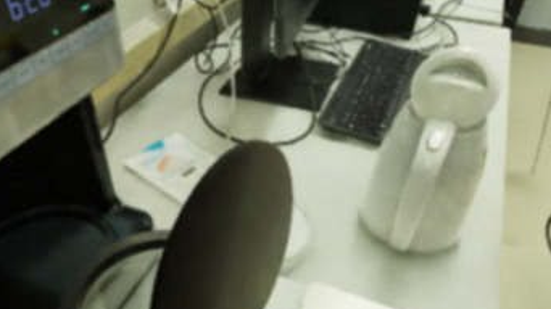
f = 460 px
Input: Give me the longest visible dimension of the white kettle near column 429, row 173.
A) 282 millimetres
B) 1325 millimetres
C) 791 millimetres
D) 472 millimetres
Output: A)
Input: Find the depth of the white kettle near column 429, row 173.
A) 1083 millimetres
B) 550 millimetres
Output: B)
Input: Looking at the picture, what's the actual width of the white kettle near column 429, row 173?
A) 134 millimetres
B) 48 millimetres
C) 68 millimetres
D) 95 millimetres
Output: A)
